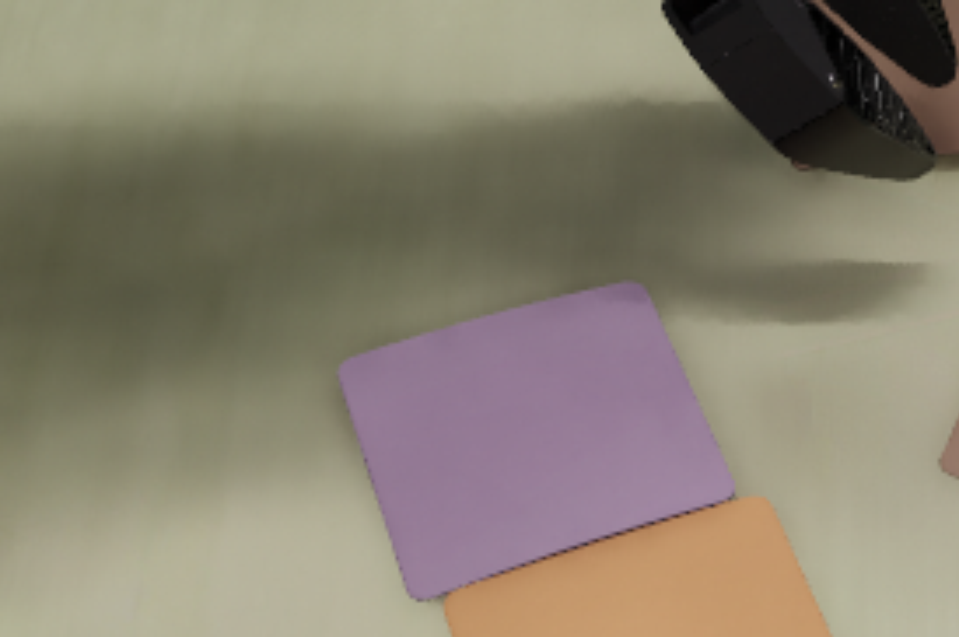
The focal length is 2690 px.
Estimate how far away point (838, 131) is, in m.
0.754
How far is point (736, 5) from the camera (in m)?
0.738
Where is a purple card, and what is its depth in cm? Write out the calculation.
Location: (456, 495)
Opposite edges: (371, 484), (689, 379)
Span in pixels = sqrt((689 - 371)^2 + (484 - 379)^2) = 335 px
Real span: about 10.0 cm
Depth = focal length * real span / span in pixels = 2690 * 10.0 / 335 = 80.3 cm
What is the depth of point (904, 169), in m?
0.783
